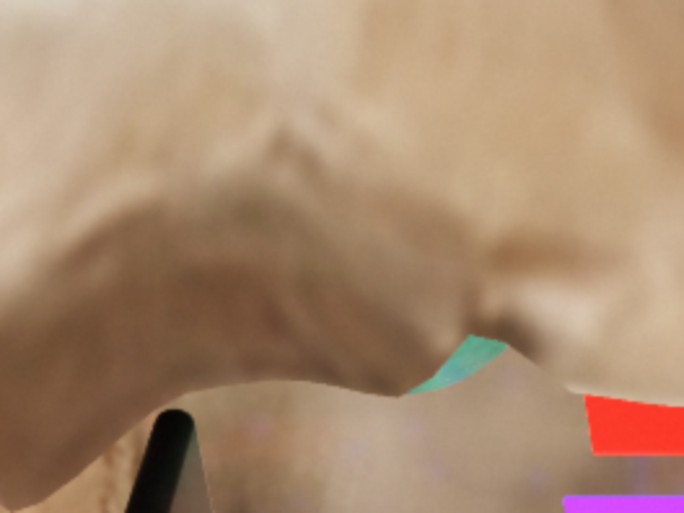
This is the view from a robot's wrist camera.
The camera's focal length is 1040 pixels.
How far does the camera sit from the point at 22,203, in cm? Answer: About 6.4 centimetres.
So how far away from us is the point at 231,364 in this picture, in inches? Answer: About 2.4 inches.
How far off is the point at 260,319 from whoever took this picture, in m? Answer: About 0.061 metres.
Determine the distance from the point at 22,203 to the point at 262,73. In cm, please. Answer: About 1.6 centimetres.
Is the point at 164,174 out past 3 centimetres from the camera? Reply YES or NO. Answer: YES.
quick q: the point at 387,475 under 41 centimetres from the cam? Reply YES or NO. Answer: YES.
